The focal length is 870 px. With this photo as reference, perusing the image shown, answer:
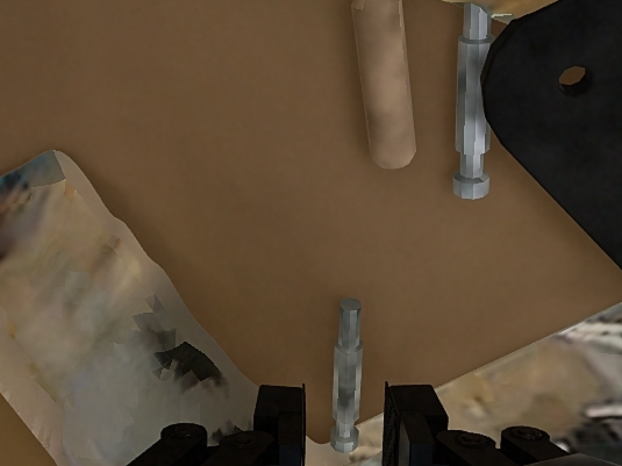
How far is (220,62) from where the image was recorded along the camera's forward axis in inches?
5.89

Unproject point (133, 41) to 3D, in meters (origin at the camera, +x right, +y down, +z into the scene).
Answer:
(-0.030, -0.033, 0.149)

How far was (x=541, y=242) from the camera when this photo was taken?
164mm

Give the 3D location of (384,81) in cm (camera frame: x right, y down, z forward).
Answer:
(1.2, -2.4, 14.1)

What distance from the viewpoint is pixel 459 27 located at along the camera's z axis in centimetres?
14.3

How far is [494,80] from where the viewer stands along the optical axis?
0.136 m

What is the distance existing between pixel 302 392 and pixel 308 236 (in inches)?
1.16

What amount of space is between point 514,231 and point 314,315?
4.3cm

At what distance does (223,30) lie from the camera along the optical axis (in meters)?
0.146

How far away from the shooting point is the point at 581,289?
16.9cm

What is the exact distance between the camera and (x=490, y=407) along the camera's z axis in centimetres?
18.1

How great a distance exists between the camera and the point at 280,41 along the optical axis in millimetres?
147

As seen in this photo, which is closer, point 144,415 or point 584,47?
point 584,47

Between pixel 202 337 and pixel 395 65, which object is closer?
pixel 395 65

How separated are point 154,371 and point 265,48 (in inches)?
2.36

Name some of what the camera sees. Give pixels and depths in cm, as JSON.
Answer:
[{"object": "loose dowel", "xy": [384, 61], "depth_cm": 13.9}, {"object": "loose bolt", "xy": [350, 387], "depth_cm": 17.9}]

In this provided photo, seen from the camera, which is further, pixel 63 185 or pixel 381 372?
pixel 381 372

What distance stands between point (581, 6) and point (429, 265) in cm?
5.9
